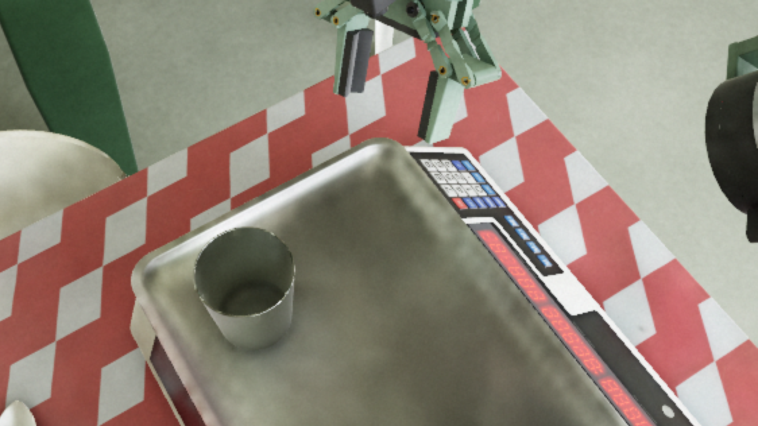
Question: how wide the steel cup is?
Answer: I'd say 66 mm.

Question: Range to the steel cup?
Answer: Depth: 610 mm.

